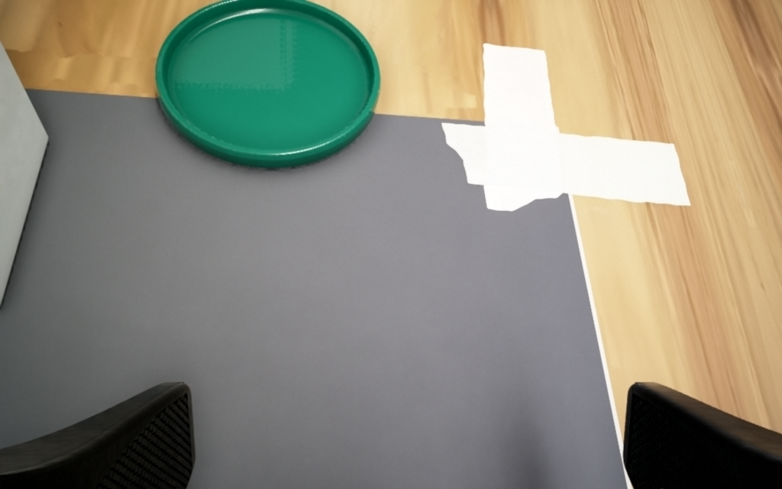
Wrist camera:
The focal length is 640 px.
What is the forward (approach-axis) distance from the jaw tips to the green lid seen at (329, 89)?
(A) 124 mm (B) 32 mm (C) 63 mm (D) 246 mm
(A) 124 mm
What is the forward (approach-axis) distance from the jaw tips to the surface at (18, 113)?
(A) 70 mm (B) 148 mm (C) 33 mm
(A) 70 mm
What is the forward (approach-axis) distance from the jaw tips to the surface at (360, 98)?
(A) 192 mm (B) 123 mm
(B) 123 mm
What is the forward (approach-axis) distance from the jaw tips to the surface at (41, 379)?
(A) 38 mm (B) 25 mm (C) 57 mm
(A) 38 mm
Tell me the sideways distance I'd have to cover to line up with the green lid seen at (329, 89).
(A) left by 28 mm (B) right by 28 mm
(A) left by 28 mm
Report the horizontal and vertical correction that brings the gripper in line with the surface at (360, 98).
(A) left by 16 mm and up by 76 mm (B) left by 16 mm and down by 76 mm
(A) left by 16 mm and up by 76 mm
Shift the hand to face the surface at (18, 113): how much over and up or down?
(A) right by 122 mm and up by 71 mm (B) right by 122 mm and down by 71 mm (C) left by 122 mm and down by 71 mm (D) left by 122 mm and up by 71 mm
(D) left by 122 mm and up by 71 mm
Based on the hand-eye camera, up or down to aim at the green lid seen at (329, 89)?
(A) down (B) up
(B) up
